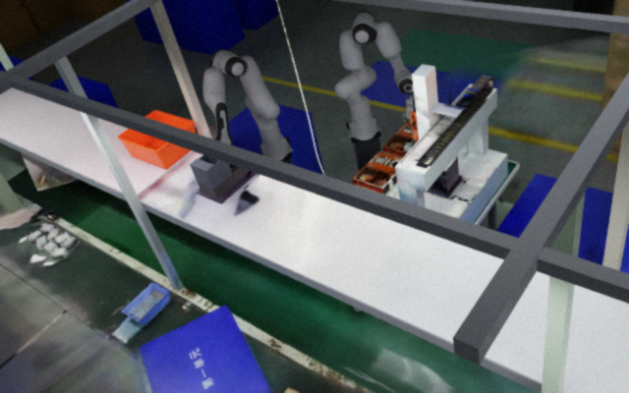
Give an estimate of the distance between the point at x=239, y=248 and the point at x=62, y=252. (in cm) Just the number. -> 143
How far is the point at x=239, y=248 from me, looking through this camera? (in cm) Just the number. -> 218
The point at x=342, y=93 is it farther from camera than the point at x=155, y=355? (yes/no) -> Yes.
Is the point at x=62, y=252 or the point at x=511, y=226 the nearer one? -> point at x=511, y=226
